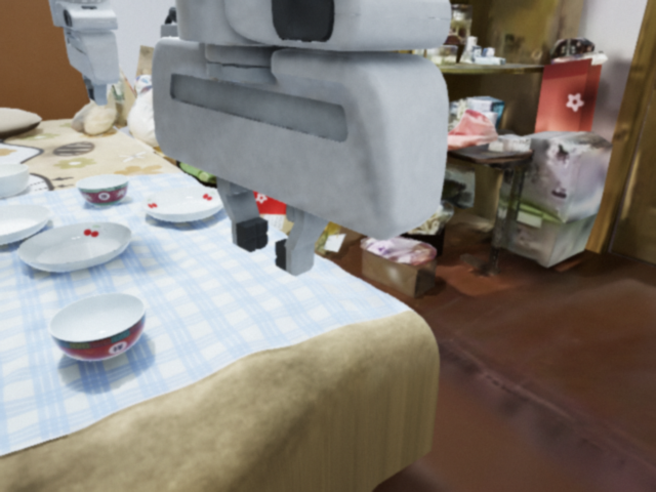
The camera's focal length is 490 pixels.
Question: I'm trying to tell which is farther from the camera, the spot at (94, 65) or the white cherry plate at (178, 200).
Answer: the white cherry plate at (178, 200)

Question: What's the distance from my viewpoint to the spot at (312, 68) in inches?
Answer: ~7.6 inches

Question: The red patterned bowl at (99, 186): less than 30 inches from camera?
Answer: no

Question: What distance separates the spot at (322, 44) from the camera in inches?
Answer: ~7.1 inches

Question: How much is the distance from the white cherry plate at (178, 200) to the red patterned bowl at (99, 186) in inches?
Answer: ~8.2 inches

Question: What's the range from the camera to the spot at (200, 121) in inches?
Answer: ~10.9 inches

